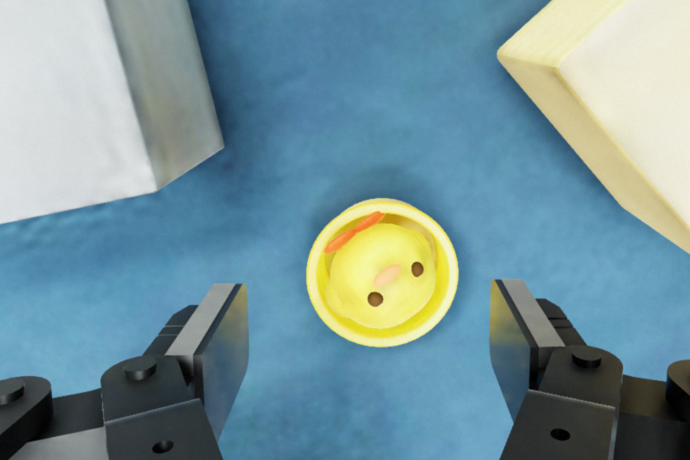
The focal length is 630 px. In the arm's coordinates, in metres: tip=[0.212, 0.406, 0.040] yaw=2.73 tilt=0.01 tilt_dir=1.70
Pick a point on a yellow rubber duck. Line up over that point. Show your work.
Yellow rubber duck: pixel (367, 280)
Going straight down, the gripper lands at: (370, 270)
Gap right in the picture: about -0.001 m
Gap up in the picture: about -0.003 m
Picture right, in the arm's axes = (cos(yaw), sin(yaw)) = (cos(2.73), sin(2.73)) = (-0.916, 0.400)
Picture up, in the arm's axes = (-sin(yaw), cos(yaw)) = (-0.400, -0.916)
Move = gap right * picture right + gap up * picture up = -0.001 * (-0.916, 0.400) + (-0.003) * (-0.400, -0.916) = (0.002, 0.002) m
Goal = tip + move = (0.212, 0.406) + (0.002, 0.002) = (0.214, 0.408) m
Distance to move = sqrt(0.002^2 + 0.002^2) = 0.003 m
Lined up before the move (within 0.02 m)? 0.003 < 0.02, so yes
